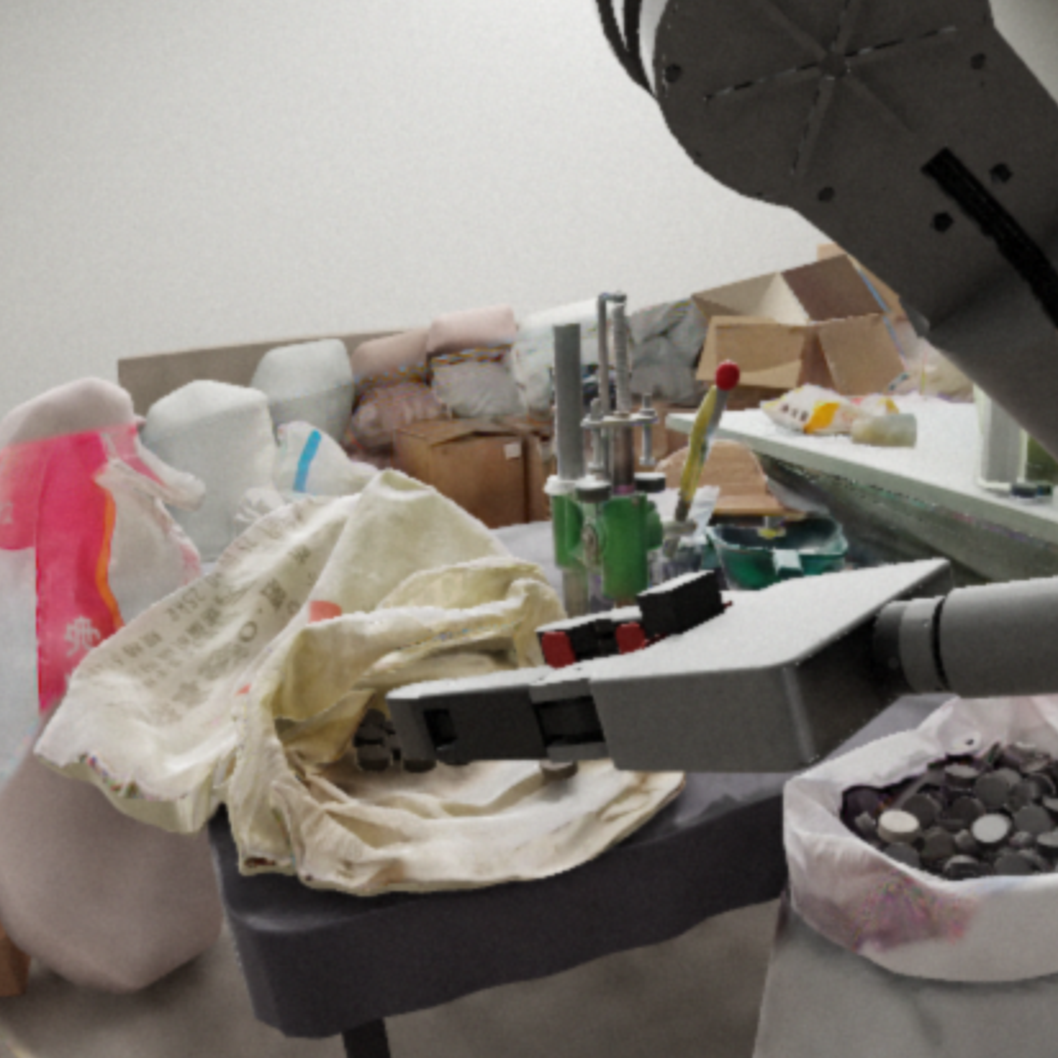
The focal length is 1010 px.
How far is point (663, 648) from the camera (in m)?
0.475
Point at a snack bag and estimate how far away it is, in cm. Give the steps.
Location: (817, 419)
Edges: (760, 410), (862, 410)
Span in the image = 862 - 760 = 102 px
Physical span ~ 15.9 cm
Depth = focal length * physical span / span in the image = 1010 * 15.9 / 102 = 157.4 cm
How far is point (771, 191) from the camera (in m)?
0.201
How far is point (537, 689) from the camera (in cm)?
48.8
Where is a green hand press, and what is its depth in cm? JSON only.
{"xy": [594, 540], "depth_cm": 95.9}
